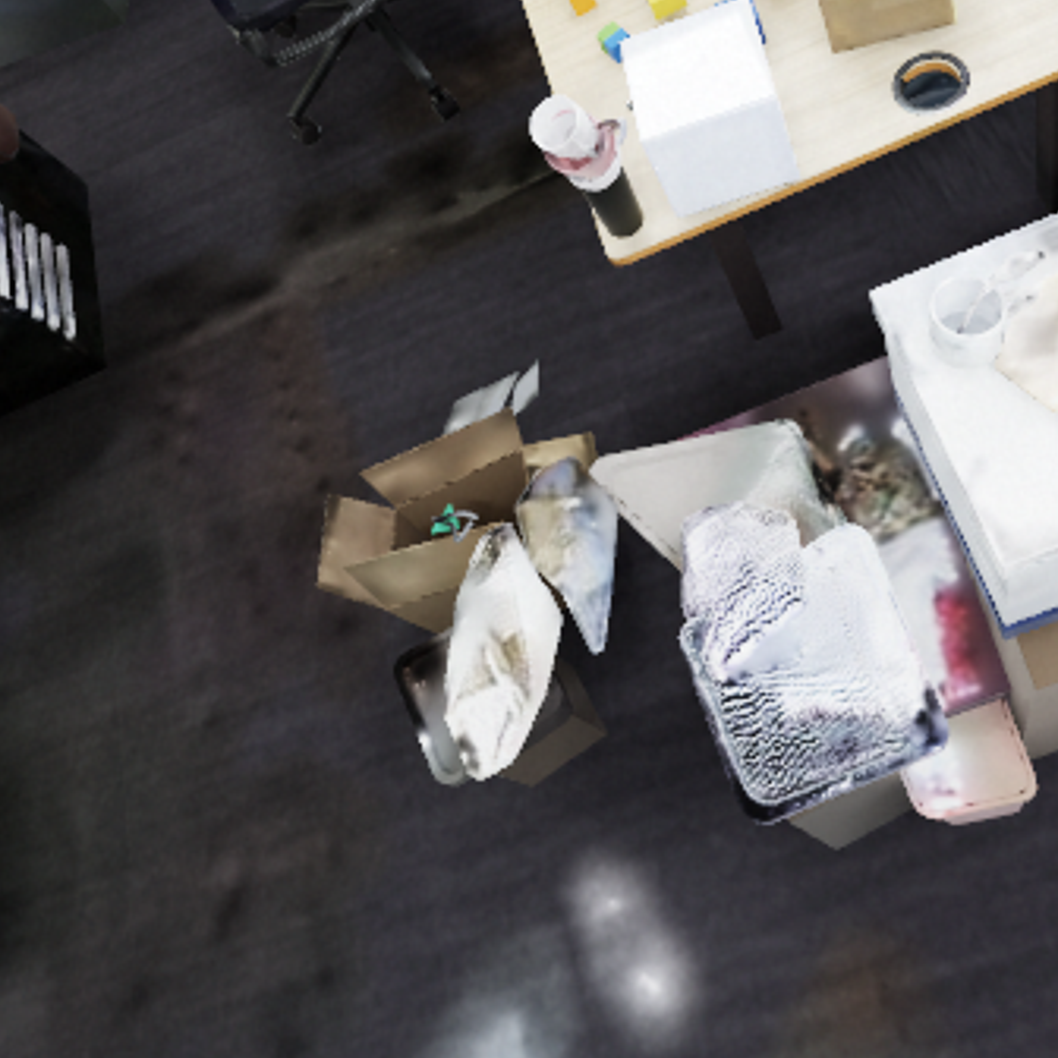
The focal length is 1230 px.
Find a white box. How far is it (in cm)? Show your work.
Pixel: (681, 118)
Edges: (677, 20), (736, 199)
Apparent span = sqrt((736 - 677)^2 + (199 - 20)^2) = 188 px
Physical span ≈ 22.6 cm
Depth = focal length * physical span / apparent span = 1230 * 22.6 / 188 = 147.9 cm
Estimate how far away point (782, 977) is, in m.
1.983
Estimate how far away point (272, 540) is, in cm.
261.1
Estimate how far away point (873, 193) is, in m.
2.488
